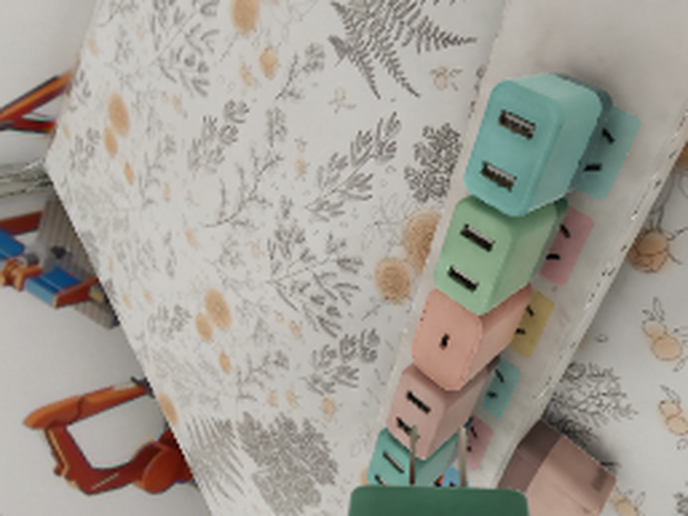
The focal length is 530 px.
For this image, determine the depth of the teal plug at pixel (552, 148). It's 150 mm away.
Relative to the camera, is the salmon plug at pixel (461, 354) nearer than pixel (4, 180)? yes
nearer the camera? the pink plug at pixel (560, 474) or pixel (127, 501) Pretty sure it's the pink plug at pixel (560, 474).
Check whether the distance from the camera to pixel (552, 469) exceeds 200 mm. yes
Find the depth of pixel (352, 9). Roughly 283 mm from the viewpoint.
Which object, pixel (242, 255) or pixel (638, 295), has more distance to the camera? Farther: pixel (242, 255)
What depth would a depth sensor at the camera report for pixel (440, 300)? Its depth is about 205 mm.
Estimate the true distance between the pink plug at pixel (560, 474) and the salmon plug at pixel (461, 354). Estimated: 94 mm.
